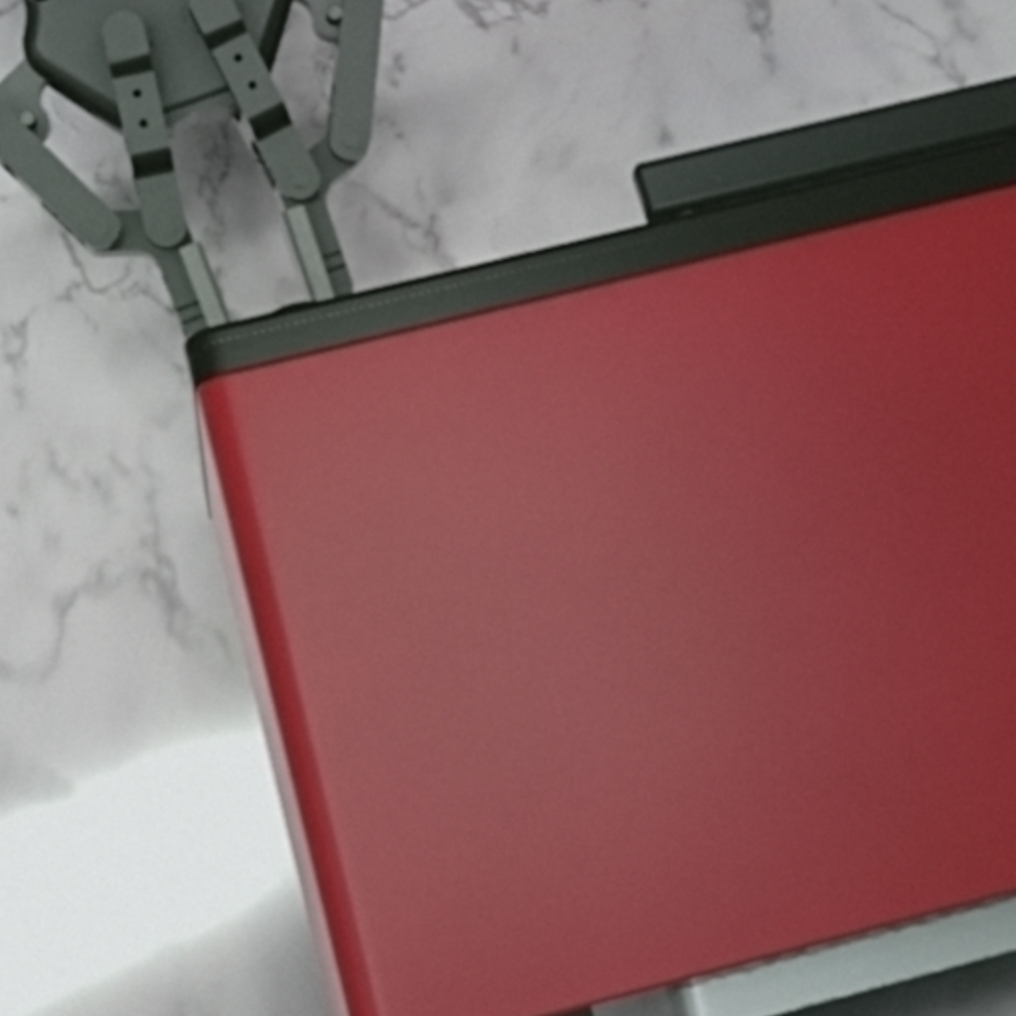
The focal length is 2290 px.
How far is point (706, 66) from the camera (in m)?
0.808
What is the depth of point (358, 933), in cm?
52.7
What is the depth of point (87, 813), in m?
0.719
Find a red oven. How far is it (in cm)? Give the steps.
Pixel: (623, 522)
Endpoints: (725, 142), (929, 972)
Apparent span = sqrt((929 - 725)^2 + (972 - 142)^2) = 855 px
Real span ≈ 21.6 cm
Depth = focal length * real span / apparent span = 2290 * 21.6 / 855 = 57.9 cm
